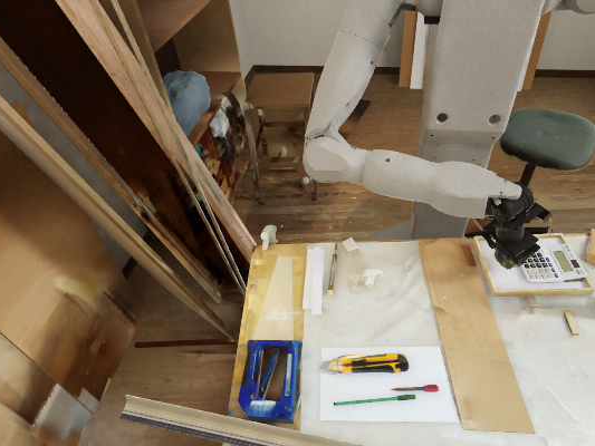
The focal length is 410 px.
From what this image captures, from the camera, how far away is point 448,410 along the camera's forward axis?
0.81m

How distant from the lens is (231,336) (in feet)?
5.99

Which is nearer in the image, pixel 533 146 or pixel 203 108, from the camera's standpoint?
pixel 533 146

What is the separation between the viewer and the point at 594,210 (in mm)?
2383

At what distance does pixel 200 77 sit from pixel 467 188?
69.17 inches

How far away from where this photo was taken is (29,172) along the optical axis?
1.36 meters

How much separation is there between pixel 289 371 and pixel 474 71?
0.77 meters

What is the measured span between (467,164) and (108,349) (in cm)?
170.4

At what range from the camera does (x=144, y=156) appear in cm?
162.0

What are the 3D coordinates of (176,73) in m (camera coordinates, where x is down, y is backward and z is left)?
(-0.804, -2.228, 0.643)

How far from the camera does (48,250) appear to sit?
1469mm

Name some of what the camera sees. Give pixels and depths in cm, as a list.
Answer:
- brown strip [483, 381]: 84.6 cm
- stool [541, 142]: 173.2 cm
- long thin straight strip [199, 427]: 83.7 cm
- large white sheet [356, 386]: 86.6 cm
- clear sheet [274, 279]: 109.1 cm

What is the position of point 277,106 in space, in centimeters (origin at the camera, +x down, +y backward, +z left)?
(-63.5, -224.8, 10.8)

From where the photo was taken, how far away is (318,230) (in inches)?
97.07

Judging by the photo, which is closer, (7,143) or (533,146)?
(7,143)

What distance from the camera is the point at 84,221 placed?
164.0 cm

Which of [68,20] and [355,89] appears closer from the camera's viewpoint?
[355,89]

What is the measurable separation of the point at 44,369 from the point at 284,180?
177.1 cm
